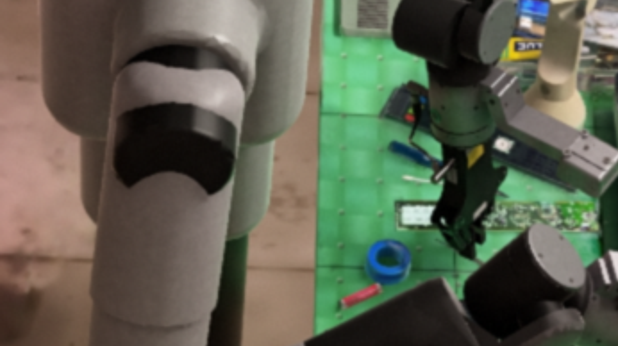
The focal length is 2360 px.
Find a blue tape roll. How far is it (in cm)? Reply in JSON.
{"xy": [381, 252], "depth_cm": 217.7}
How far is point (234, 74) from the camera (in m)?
1.649
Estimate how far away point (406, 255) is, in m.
2.167
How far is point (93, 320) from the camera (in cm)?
166.8
